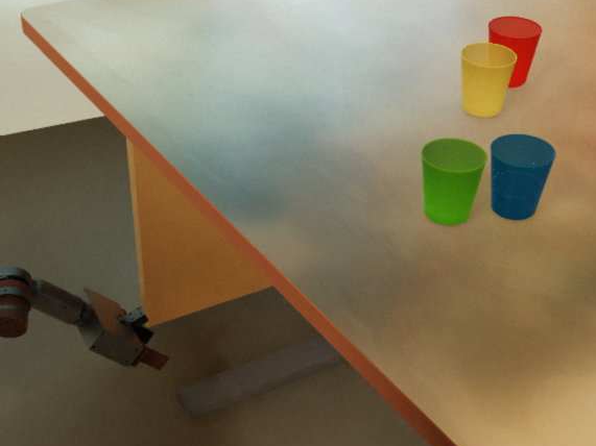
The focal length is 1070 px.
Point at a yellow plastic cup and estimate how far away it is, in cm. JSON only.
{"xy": [485, 91], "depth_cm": 142.7}
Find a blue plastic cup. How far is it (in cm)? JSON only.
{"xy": [518, 171], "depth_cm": 121.1}
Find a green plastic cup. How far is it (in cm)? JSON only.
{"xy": [444, 194], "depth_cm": 121.7}
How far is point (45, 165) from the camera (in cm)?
269.8
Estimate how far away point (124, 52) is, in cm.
157.2
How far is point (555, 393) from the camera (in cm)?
103.4
